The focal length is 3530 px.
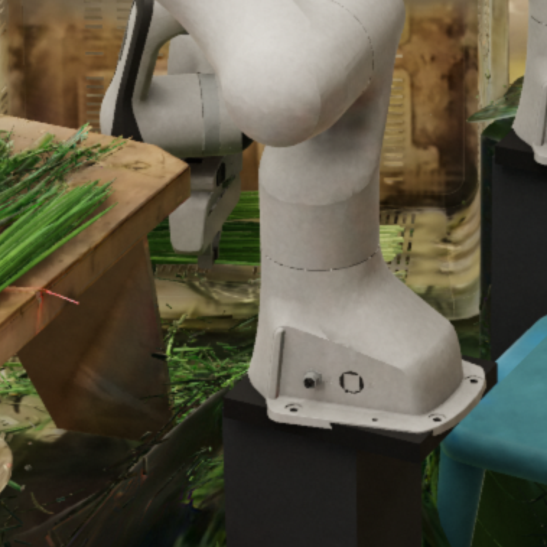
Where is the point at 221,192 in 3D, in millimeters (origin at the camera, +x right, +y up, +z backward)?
(-62, 97, -4210)

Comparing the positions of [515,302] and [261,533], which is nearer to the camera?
[261,533]

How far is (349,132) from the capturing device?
319.9 centimetres

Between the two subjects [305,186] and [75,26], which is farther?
[75,26]

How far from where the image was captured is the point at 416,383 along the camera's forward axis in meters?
3.215

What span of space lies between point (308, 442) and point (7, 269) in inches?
16.47

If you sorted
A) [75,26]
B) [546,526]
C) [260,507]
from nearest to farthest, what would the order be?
[260,507], [546,526], [75,26]

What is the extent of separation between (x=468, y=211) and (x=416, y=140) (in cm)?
11.4

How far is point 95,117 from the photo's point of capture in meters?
4.497

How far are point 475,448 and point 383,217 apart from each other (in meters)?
0.966

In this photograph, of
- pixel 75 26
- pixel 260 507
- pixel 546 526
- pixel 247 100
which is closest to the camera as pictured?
pixel 247 100

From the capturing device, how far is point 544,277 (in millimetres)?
3816

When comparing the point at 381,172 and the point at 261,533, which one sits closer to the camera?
the point at 261,533

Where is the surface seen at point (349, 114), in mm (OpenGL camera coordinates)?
(69, 144, -3197)

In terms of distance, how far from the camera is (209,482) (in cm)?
364.1

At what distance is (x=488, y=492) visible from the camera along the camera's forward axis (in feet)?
12.043

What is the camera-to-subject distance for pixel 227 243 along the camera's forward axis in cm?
429.4

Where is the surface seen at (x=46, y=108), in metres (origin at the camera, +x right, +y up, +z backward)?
(-0.289, 0.210, -4.499)

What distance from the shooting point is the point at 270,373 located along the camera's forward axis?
10.672 feet

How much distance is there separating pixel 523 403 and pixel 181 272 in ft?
2.619

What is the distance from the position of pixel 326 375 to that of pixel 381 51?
30.6 cm

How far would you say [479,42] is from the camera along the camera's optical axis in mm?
4358

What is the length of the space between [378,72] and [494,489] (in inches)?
26.19
